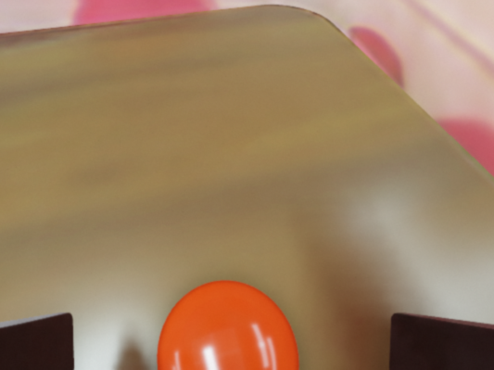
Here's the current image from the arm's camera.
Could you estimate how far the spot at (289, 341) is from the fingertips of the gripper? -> The fingertips are 27 mm from the spot at (289, 341).
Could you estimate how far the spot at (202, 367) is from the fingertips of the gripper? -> The fingertips are 18 mm from the spot at (202, 367).
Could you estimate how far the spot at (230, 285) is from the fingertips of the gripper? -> The fingertips are 28 mm from the spot at (230, 285).
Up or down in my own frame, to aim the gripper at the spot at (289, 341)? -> For pointing at the spot at (289, 341), the required vertical shift in the tool frame is down.
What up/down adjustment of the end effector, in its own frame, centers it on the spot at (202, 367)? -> The gripper's vertical error to the spot at (202, 367), expressed in its own frame, is 13 mm down.
